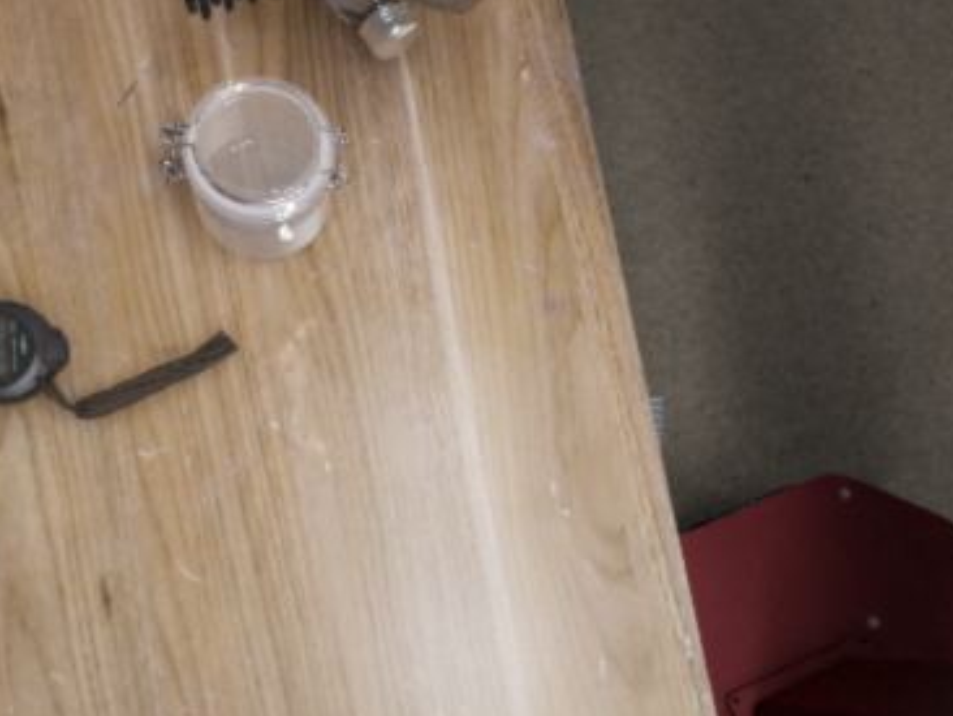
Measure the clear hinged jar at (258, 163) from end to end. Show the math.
Actual size: about 10.3 cm
Edges: (196, 101), (322, 227)
Apparent size = sqrt((322 - 196)^2 + (227 - 101)^2) = 178 px
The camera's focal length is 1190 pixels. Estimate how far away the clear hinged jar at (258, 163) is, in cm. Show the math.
Depth = focal length * actual size / apparent size = 1190 * 10.3 / 178 = 68.9 cm
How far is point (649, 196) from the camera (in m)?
1.691
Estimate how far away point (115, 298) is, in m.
0.693
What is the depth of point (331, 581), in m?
0.682
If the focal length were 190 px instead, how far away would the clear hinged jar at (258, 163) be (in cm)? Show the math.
Depth = focal length * actual size / apparent size = 190 * 10.3 / 178 = 11.0 cm
